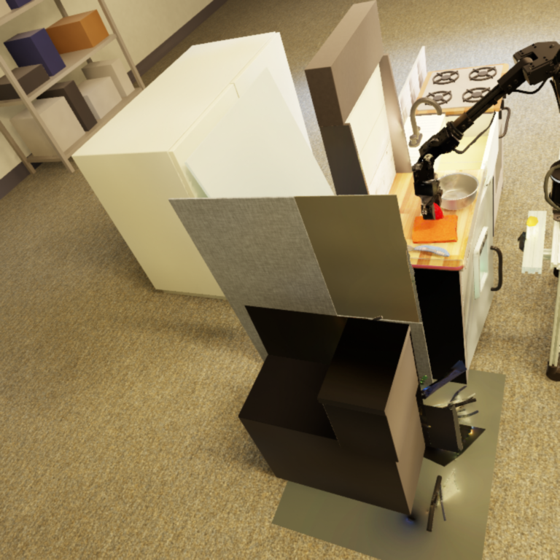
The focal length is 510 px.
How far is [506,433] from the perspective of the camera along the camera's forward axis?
140.0 centimetres

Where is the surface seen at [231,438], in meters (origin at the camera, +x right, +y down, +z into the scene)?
(-0.155, 0.507, 1.636)

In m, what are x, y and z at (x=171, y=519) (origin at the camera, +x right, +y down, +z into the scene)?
(-0.317, 0.701, 1.497)

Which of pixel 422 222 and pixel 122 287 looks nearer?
pixel 422 222

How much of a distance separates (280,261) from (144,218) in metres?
0.784

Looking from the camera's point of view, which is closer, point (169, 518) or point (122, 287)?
point (169, 518)

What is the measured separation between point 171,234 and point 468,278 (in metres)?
1.073

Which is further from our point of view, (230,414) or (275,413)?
(230,414)

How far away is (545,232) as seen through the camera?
1886 millimetres

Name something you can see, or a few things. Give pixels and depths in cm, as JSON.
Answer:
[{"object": "orange cloth", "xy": [428, 230], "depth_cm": 127.7}, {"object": "door", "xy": [483, 276], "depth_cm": 148.5}]

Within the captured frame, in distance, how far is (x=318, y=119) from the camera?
1088mm

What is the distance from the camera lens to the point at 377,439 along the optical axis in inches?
41.60

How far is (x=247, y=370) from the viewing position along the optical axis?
181.8cm

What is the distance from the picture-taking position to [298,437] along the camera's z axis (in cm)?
122.9

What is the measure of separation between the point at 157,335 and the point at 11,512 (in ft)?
2.541

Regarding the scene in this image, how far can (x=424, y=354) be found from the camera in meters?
1.426

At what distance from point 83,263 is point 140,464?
1.314 metres

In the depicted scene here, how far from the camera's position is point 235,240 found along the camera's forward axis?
1.317 metres
